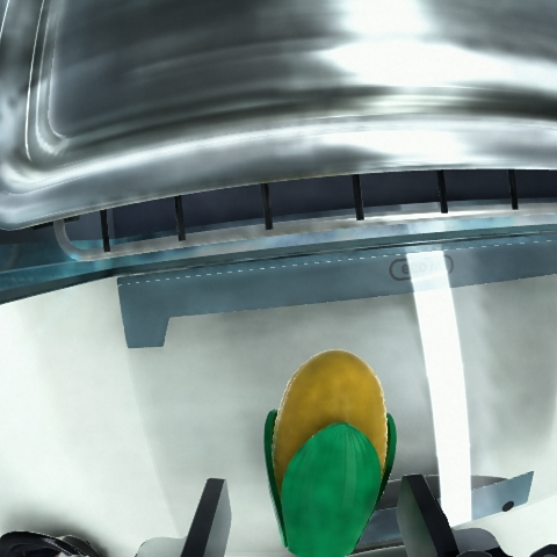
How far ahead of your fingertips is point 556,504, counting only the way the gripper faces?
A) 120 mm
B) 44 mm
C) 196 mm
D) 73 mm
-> D
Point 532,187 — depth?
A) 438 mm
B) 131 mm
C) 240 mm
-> B
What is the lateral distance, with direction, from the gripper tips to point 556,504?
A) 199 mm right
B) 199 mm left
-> A
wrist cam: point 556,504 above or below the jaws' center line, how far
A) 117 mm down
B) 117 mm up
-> A
